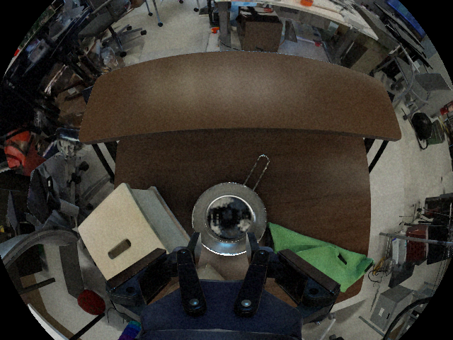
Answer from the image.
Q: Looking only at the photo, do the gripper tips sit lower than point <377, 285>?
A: No.
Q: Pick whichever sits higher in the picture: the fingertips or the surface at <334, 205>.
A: In the picture, the surface at <334, 205> appears higher than the fingertips.
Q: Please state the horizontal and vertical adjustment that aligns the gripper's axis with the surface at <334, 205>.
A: To line the gripper up with the surface at <334, 205> in its own frame, it should move 243 mm right and 17 mm down.
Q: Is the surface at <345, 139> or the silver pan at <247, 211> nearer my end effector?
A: It would be the silver pan at <247, 211>.
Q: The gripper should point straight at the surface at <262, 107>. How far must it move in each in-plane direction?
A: About 51 mm right and 154 mm up.
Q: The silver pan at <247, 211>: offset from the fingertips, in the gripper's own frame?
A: Move 43 mm right, 17 mm down and 148 mm forward.
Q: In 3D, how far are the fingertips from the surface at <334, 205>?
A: That's about 285 mm.
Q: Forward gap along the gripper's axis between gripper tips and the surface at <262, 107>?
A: Approx. 57 mm.
